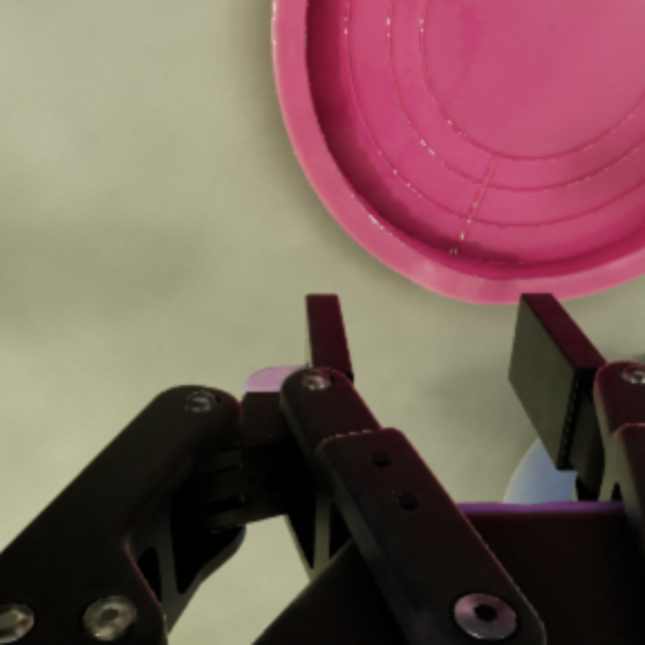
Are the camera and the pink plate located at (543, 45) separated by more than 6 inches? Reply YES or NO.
YES
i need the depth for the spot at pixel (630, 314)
About 11.9 inches
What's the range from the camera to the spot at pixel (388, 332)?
About 11.6 inches
